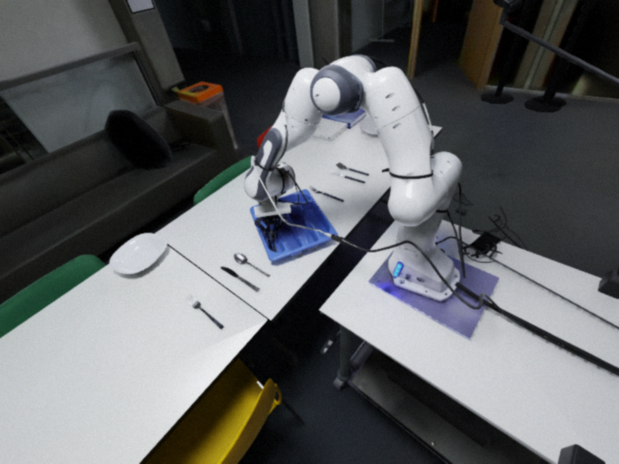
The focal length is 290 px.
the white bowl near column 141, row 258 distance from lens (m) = 1.2
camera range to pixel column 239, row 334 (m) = 0.9
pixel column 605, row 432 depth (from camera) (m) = 0.6
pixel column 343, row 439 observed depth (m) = 1.3
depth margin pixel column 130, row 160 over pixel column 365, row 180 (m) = 1.0
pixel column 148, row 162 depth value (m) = 2.4
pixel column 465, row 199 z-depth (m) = 2.3
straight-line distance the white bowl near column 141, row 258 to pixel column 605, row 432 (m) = 1.5
